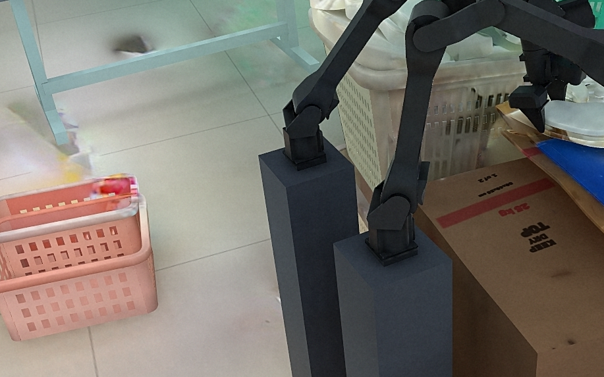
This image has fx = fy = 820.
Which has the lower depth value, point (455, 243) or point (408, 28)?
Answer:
point (408, 28)
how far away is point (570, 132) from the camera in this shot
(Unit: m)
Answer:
1.48 meters
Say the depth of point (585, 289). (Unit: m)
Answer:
1.32 meters
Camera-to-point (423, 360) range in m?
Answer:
1.35 meters
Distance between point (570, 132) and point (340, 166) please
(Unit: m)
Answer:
0.43 meters
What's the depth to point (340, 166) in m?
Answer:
1.54 meters
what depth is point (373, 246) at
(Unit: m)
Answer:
1.28 meters
